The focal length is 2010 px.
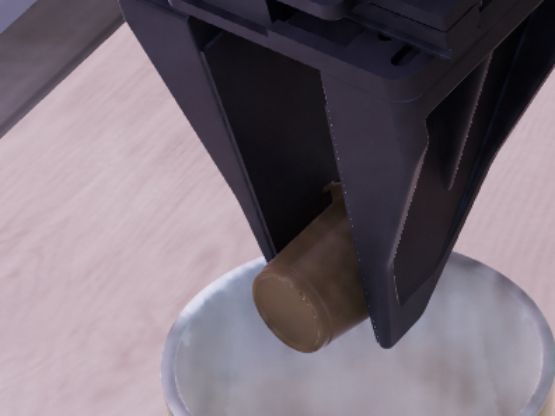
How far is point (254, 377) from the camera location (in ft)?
1.494

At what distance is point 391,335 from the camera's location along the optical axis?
0.407 m

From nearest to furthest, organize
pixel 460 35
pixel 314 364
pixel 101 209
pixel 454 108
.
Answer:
1. pixel 460 35
2. pixel 454 108
3. pixel 314 364
4. pixel 101 209

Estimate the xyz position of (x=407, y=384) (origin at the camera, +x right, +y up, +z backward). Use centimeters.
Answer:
(3.0, -4.1, -46.4)

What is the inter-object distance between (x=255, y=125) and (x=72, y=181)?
0.768 feet

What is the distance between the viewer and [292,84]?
40.1cm

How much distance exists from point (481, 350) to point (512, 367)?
0.036 feet

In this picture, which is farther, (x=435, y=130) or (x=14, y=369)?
(x=14, y=369)

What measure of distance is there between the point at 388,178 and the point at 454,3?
4.2 cm

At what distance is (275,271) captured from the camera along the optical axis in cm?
40.0

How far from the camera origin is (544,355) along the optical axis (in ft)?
1.349

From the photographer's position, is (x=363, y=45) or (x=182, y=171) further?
(x=182, y=171)

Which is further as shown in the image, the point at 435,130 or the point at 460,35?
the point at 435,130

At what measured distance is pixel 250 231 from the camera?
593 millimetres

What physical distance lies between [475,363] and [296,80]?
87 mm

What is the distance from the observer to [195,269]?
1.902 ft

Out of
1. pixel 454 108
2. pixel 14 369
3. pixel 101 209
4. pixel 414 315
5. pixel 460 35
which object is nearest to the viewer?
pixel 460 35

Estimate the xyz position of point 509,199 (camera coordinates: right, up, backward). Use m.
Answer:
(0.069, 0.002, -0.598)

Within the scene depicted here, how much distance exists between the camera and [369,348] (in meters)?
0.461

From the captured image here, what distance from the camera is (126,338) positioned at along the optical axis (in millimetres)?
555

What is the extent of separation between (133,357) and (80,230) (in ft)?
0.216

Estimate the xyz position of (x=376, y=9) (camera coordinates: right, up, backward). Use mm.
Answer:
(17, 34, -342)

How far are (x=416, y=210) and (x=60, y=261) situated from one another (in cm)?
21.6
